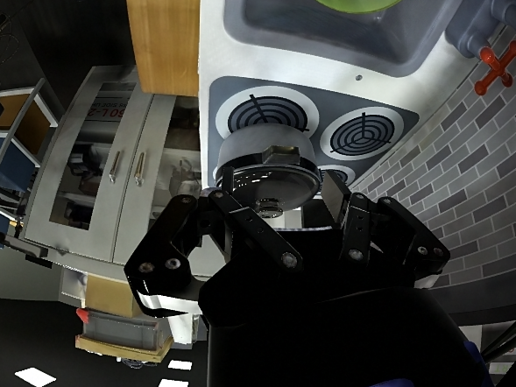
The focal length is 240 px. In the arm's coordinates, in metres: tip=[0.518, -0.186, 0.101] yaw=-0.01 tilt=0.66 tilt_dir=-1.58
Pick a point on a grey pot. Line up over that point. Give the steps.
Grey pot: at (255, 144)
Spot straight below the gripper: (271, 93)
Error right in the picture ≈ -0.013 m
Error up in the picture ≈ -0.039 m
Picture right, in the arm's axes = (cos(yaw), sin(yaw)) = (cos(-0.01), sin(-0.01)) = (1.000, -0.010)
Picture up, in the arm's axes = (-sin(yaw), cos(yaw)) = (0.010, 1.000)
Move = error right × picture right + error up × picture up = -0.013 × (1.000, -0.010) + (-0.039) × (0.010, 1.000) = (-0.013, -0.039) m
Target = tip + move = (0.518, -0.186) + (-0.013, -0.039) = (0.505, -0.225) m
Length of the move = √((-0.013)² + (-0.039)²) = 0.041 m
Lined up already (within 0.02 m)? 0.041 ≥ 0.02, so no
